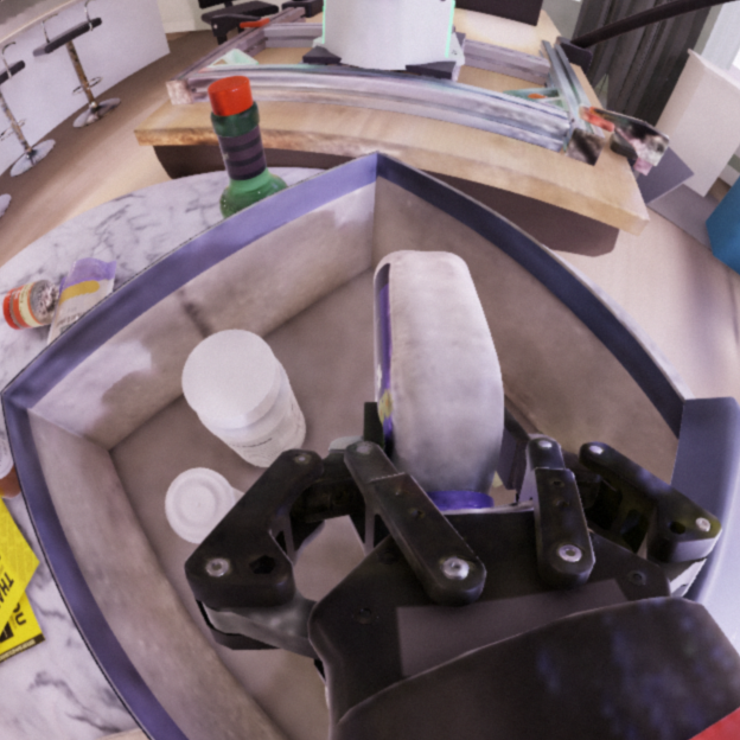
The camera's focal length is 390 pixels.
sensor-to-point at 313,672 distance - 191mm
the point at 719,327 distance from lens - 1243mm
spatial distance the point at 719,327 to the point at 100,365 - 2011mm
lens-to-point at 208,458 distance - 250mm
camera-to-point at 423,735 distance - 30mm
